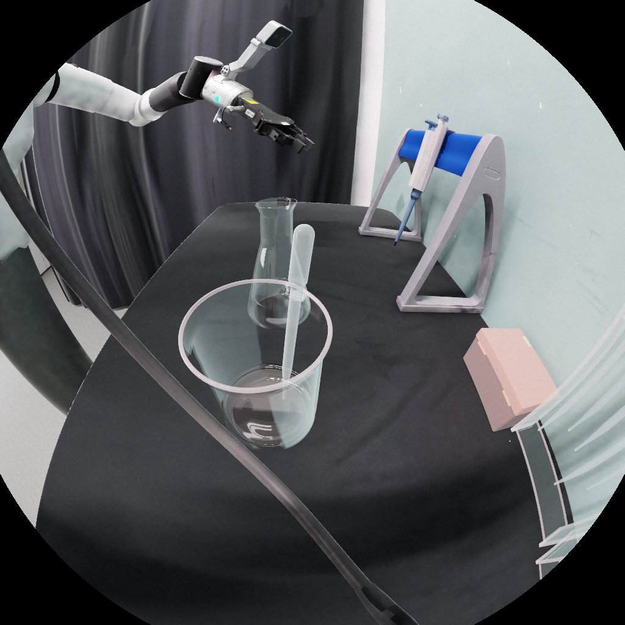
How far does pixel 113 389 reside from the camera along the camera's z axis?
208 millimetres

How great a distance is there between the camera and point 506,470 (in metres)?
0.156

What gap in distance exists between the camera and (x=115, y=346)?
0.255m

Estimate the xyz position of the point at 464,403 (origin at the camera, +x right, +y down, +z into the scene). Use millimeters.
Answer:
(173, 103, 226)

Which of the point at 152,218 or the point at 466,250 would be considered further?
the point at 152,218

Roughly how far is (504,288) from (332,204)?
61.7 centimetres

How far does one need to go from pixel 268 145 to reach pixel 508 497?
45.16 inches

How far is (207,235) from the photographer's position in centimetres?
53.2

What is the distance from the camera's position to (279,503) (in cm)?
15.2

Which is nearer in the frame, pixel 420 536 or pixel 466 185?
pixel 420 536

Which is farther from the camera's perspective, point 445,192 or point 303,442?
point 445,192

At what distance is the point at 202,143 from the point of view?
0.768m

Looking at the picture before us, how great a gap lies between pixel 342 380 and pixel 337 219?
51.6 centimetres

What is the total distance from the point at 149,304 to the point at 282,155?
808 millimetres

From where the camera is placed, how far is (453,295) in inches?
15.29

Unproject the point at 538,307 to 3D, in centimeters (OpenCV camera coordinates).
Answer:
(30.2, -0.6, 22.4)

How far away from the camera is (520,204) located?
235 mm
